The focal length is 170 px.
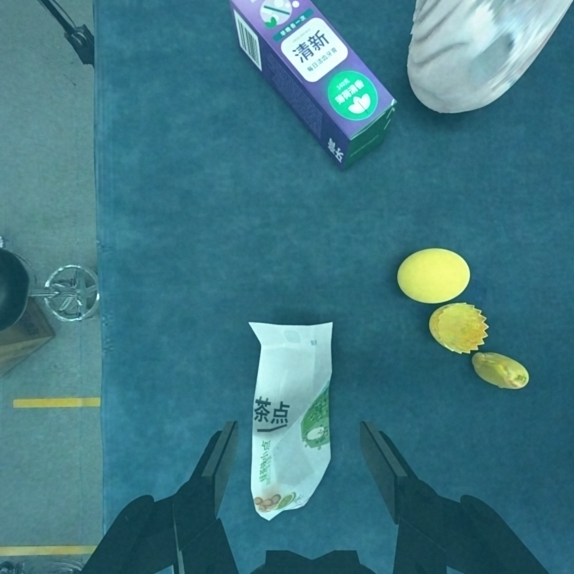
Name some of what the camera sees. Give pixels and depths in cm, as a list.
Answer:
- yellow scalloped cup [458, 323]: 17.5 cm
- yellow ball [438, 281]: 13.5 cm
- small yellow lumpy toy [503, 365]: 15.6 cm
- large white snack bag [298, 423]: 14.5 cm

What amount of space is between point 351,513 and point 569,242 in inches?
14.88

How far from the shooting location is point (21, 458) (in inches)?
35.90

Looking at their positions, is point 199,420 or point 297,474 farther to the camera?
point 199,420

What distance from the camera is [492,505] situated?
0.176 meters

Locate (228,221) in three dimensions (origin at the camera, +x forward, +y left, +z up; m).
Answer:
(0.184, 0.064, 0.072)

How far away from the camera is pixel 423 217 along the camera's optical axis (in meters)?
0.185

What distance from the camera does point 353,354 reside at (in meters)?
0.180

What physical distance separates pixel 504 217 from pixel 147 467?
47.4cm

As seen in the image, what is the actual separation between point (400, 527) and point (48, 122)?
1986 millimetres

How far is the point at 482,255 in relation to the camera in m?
0.184

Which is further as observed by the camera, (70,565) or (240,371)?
(70,565)

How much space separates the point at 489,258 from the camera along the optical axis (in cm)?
18.4

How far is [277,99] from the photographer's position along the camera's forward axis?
18.8 centimetres

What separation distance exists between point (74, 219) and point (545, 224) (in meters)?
1.716

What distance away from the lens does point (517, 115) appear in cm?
18.8

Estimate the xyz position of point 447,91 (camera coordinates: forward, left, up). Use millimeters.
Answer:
(150, -145, 177)

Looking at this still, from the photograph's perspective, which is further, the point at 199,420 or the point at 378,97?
the point at 199,420
